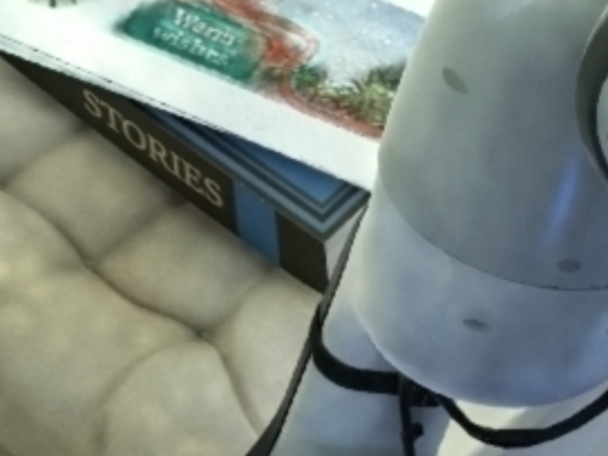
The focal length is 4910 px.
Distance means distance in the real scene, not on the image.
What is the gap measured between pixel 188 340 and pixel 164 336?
0.48 inches

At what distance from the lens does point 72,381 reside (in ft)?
7.045

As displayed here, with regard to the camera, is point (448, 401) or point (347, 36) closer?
point (448, 401)

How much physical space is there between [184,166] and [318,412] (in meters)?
0.345

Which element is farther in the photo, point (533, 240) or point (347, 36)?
point (347, 36)

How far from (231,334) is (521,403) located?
46.0cm

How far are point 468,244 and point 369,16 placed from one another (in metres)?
0.566

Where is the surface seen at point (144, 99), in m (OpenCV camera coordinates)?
(-0.072, -0.057, 2.196)

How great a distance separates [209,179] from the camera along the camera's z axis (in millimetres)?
2188

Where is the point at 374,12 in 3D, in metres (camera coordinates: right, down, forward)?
(0.032, -0.098, 2.229)

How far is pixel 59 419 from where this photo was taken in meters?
2.144

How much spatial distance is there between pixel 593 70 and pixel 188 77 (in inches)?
26.17

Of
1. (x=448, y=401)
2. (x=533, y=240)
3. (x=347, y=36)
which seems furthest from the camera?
(x=347, y=36)

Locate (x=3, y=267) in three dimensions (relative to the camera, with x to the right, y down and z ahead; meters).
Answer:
(-0.134, 0.017, 2.182)

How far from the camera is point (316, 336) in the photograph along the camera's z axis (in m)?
1.859

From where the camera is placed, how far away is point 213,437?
2138 mm

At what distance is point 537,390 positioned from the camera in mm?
1711

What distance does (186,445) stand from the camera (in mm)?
2131

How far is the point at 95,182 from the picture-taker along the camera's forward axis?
2.222m

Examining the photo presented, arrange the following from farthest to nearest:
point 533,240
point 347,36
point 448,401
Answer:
point 347,36 → point 448,401 → point 533,240

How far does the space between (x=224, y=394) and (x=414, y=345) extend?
0.447 meters

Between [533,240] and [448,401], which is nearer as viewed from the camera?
[533,240]

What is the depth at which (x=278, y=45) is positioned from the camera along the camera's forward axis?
221.5cm
